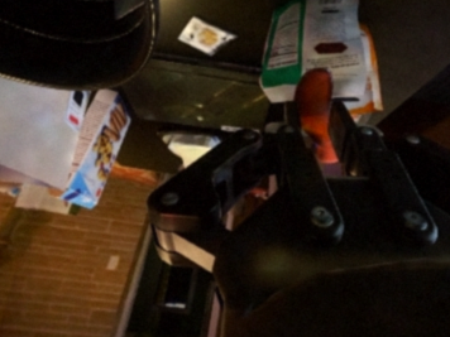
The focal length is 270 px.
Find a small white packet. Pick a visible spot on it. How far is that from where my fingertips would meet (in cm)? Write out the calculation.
Where the fingertips would meet: pixel (313, 113), depth: about 17.0 cm
Small white packet: pixel (200, 30), depth: about 53.2 cm
Forward = object depth - fingertip depth = 53.2 - 17.0 = 36.2 cm
Right of the fingertips: about -15.1 cm
Down from the fingertips: about -19.6 cm
Straight-line distance = sqrt(forward^2 + right^2 + down^2) = sqrt(36.2^2 + (-15.1)^2 + (-19.6)^2) = 43.8 cm
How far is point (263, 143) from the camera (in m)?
0.124
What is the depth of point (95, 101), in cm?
74.0
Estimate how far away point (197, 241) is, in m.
0.081
